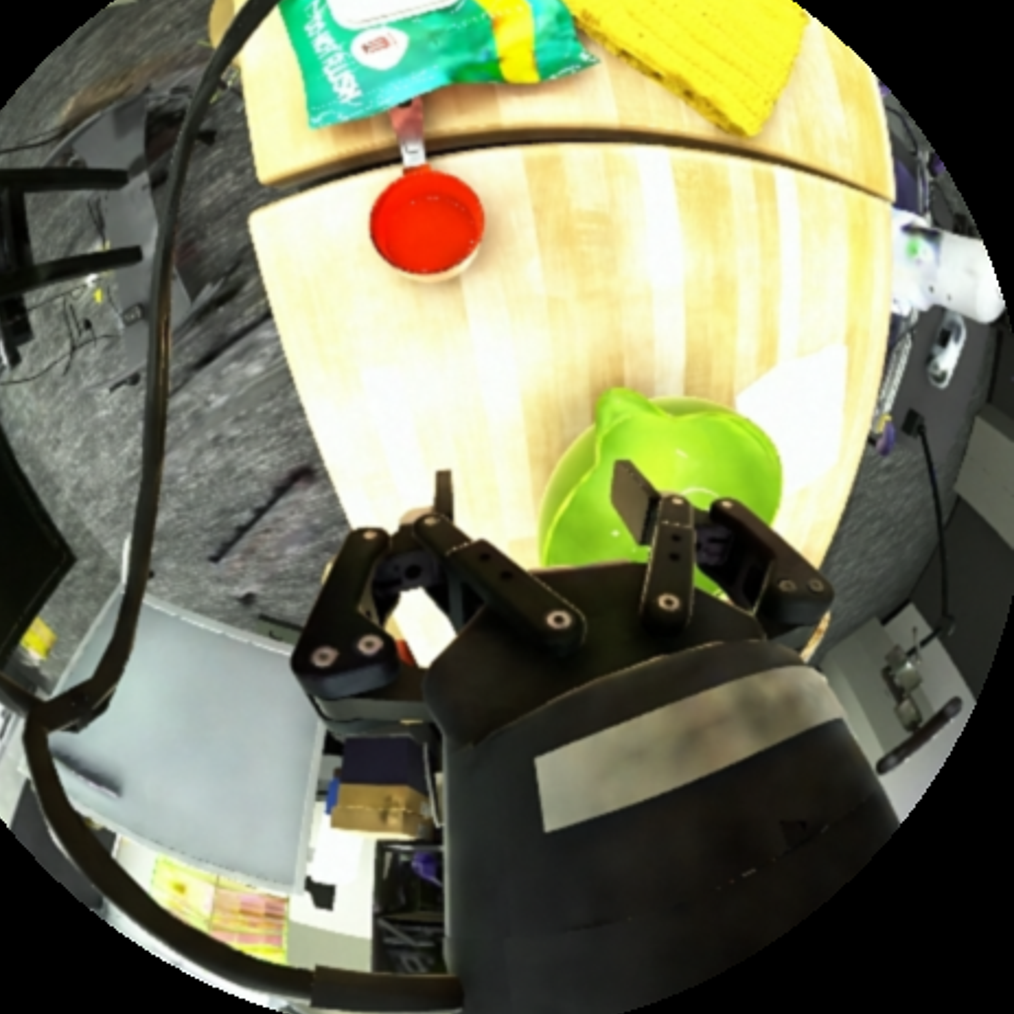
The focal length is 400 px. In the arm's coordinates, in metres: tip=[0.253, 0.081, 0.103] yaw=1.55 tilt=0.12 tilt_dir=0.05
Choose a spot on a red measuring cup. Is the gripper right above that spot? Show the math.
Red measuring cup: at (447, 215)
Where the gripper would land: (501, 390)
Error right in the picture ≈ -0.028 m
Error up in the picture ≈ 0.118 m
Picture right, in the arm's axes = (cos(yaw), sin(yaw)) = (cos(1.55), sin(1.55)) = (0.021, 1.000)
Picture up, in the arm's axes = (-sin(yaw), cos(yaw)) = (-1.000, 0.021)
Move = error right × picture right + error up × picture up = -0.028 × (0.021, 1.000) + 0.118 × (-1.000, 0.021) = (-0.119, -0.026) m
New position = tip + move = (0.253, 0.081) + (-0.119, -0.026) = (0.134, 0.055) m
Length of the move = √((-0.119)² + (-0.026)²) = 0.122 m
Lined up (within 0.02 m)? 0.122 ≥ 0.02, so no
